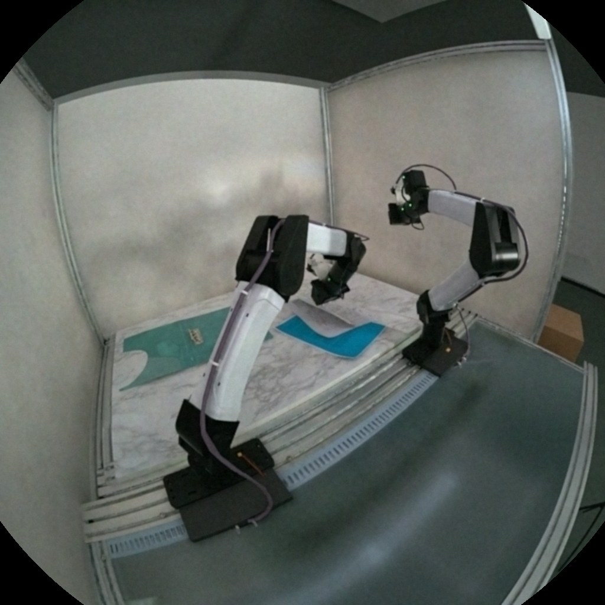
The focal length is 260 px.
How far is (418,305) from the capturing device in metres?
0.622

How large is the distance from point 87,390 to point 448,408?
0.967 metres

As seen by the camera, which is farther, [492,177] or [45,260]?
[492,177]

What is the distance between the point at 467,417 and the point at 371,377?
247 millimetres

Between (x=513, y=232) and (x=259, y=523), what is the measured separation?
64.6cm

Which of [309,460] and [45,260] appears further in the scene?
[45,260]

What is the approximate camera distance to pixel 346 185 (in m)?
1.148

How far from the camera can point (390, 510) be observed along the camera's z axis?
290mm

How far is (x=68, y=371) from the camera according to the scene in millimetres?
470

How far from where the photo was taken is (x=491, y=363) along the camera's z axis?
1.810 ft

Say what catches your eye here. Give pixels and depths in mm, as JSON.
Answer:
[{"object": "blue paper sheet", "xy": [302, 331], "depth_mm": 789}, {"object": "green folder", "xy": [201, 339], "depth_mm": 773}, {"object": "white printed paper sheet", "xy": [343, 308], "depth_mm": 901}]

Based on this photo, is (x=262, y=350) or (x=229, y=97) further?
(x=229, y=97)

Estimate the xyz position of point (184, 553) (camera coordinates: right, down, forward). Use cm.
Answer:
(-17.8, 38.0, 22.5)

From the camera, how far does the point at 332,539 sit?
260mm

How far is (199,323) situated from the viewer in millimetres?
871

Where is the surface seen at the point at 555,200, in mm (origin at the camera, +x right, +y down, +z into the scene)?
(726, -292, 438)

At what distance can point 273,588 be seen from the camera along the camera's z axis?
18.9 centimetres

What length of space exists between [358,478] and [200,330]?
67.5cm
